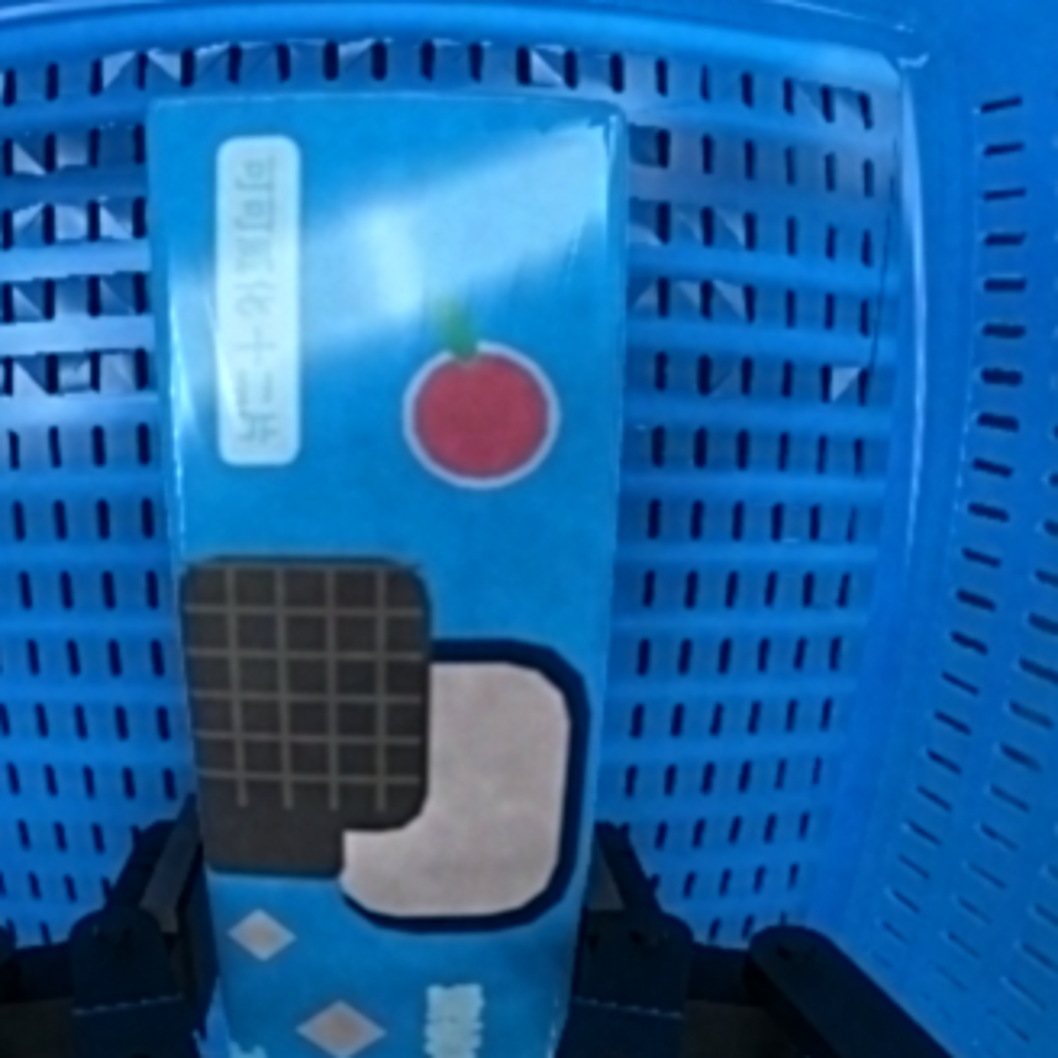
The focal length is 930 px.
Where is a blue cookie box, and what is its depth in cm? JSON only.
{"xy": [427, 262], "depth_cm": 9.2}
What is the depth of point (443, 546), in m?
0.100
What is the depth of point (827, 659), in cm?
15.6
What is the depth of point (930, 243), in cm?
13.3
